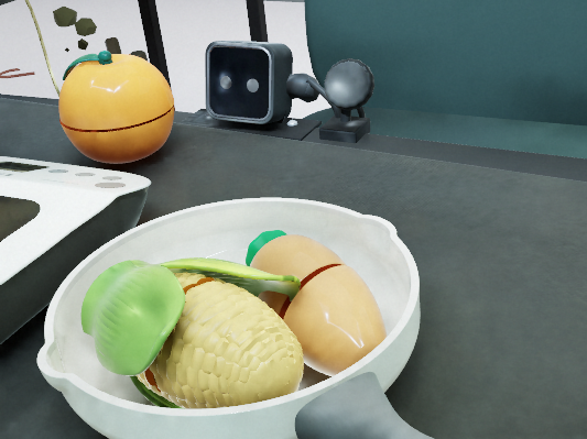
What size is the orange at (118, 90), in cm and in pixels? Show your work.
Real size: about 5.5 cm
Edge pixels: (60, 90), (171, 90)
Size in pixels = 171 - 60 = 111 px
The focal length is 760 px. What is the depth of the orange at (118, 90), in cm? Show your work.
Depth = focal length * real size / size in pixels = 760 * 5.5 / 111 = 37.7 cm
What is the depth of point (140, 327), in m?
0.207
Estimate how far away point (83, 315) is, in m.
0.246
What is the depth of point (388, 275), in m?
0.274
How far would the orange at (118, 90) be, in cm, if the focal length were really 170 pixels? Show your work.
Depth = focal length * real size / size in pixels = 170 * 5.5 / 111 = 8.4 cm
